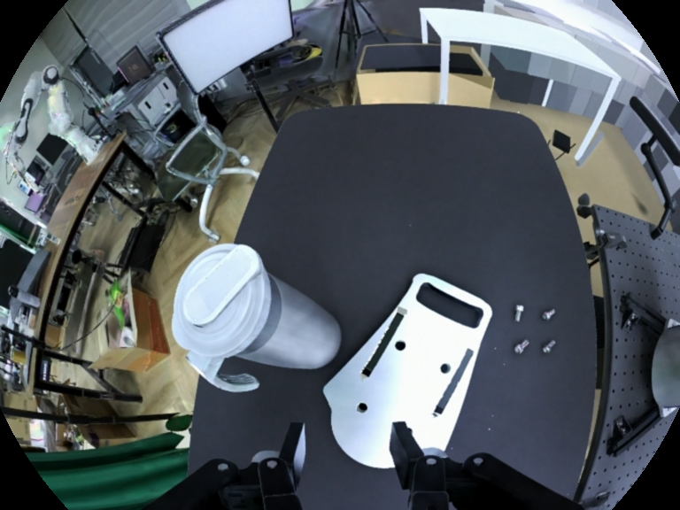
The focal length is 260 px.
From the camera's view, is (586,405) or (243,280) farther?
(586,405)

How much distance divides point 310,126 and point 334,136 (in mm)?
90

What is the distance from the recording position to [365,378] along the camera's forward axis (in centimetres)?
31.5

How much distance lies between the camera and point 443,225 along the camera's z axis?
0.41 metres

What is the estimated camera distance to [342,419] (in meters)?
0.30

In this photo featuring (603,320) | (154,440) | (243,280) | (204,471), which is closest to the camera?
(204,471)

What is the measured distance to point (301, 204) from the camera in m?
0.49

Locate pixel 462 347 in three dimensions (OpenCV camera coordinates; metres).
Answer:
(0.165, 0.125, 0.303)

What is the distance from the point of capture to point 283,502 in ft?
0.17

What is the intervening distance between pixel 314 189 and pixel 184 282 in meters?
0.36

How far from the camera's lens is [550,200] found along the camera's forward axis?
1.240 ft

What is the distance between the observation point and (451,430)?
259 millimetres

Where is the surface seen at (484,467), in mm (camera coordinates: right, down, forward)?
(55, 80, 62)

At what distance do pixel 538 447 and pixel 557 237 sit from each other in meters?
0.36

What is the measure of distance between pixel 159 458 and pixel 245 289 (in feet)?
2.29

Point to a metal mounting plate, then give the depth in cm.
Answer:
[436,411], 27.6 cm

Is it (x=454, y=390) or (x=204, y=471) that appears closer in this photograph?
(x=204, y=471)

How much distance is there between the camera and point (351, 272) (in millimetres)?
408
